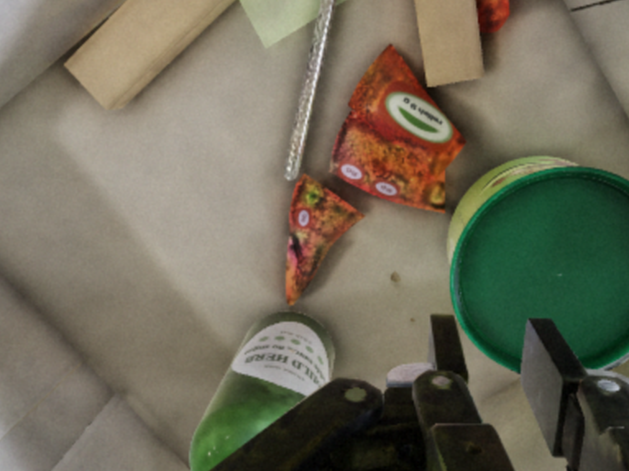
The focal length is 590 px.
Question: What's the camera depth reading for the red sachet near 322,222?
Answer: Close to 289 mm.

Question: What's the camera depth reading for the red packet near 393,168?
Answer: Close to 277 mm.

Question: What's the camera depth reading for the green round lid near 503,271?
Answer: Close to 223 mm.

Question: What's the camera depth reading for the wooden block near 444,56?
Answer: Close to 254 mm.

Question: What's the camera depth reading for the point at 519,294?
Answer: Close to 225 mm.

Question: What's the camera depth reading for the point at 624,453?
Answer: Close to 89 mm.

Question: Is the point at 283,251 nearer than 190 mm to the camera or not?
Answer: nope

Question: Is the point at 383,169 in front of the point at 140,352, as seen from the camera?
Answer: yep

